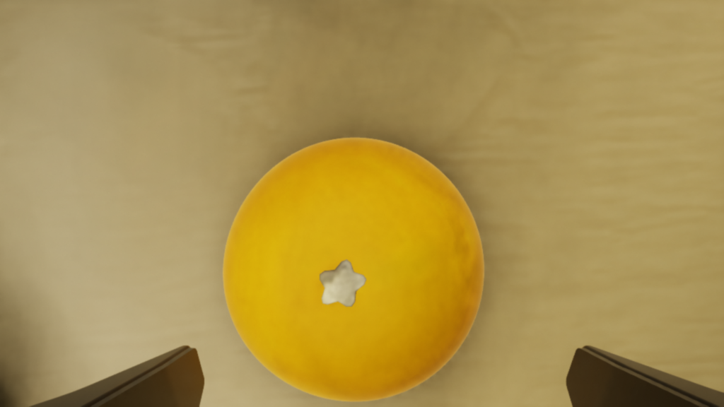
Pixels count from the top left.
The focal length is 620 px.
**Determine whether the orange fruit at <382, 258> is positioned at a distance of less than 3 inches from the camera. Return a boolean.**
false

**What's the distance to the point at <697, 146> from the camera position, in inches?**
8.6 inches

**Please report the distance between the lens and the point at <45, 305>. Measure in inches.**
8.5 inches

**Estimate how far from the lens the point at <218, 66> is. Measure in inches.**
8.5 inches

**What is the direct line distance between the point at <45, 305> and the orange fruit at <382, 258>, in inches?**
5.2 inches

